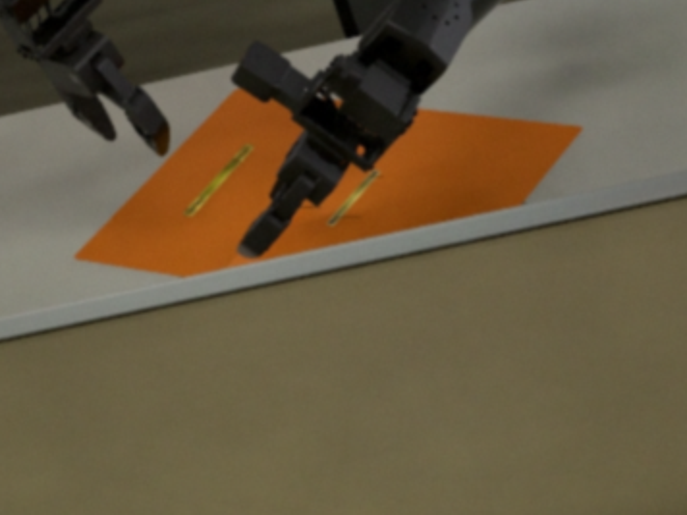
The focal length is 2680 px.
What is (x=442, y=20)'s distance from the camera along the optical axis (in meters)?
2.699

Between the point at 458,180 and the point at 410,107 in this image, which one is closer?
the point at 410,107

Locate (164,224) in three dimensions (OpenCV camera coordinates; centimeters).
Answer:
(-20.3, -3.7, 305.1)

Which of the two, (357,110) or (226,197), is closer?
(357,110)

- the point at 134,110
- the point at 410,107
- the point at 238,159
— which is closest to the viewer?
the point at 410,107

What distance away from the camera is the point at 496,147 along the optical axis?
2984mm

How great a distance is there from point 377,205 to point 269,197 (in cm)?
14.3

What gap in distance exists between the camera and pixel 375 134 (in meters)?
2.719

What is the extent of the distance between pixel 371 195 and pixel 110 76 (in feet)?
1.065

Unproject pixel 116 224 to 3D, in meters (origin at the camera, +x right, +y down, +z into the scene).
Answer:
(-0.260, -0.038, 3.080)

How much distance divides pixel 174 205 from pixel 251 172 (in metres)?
0.096

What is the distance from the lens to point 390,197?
2.964m

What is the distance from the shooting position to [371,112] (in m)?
2.697

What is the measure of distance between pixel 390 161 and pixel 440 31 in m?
0.355

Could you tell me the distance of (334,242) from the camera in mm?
2925

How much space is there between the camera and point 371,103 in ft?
8.814

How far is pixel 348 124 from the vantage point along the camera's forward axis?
9.006ft

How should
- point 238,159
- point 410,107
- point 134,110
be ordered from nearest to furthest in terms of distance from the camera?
point 410,107
point 134,110
point 238,159

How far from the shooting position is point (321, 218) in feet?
9.740

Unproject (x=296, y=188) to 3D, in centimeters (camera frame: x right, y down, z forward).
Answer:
(-4.9, -7.1, 275.4)

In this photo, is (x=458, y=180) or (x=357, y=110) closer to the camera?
(x=357, y=110)

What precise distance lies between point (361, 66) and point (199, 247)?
1.274 feet

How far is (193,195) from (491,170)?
36.0 centimetres
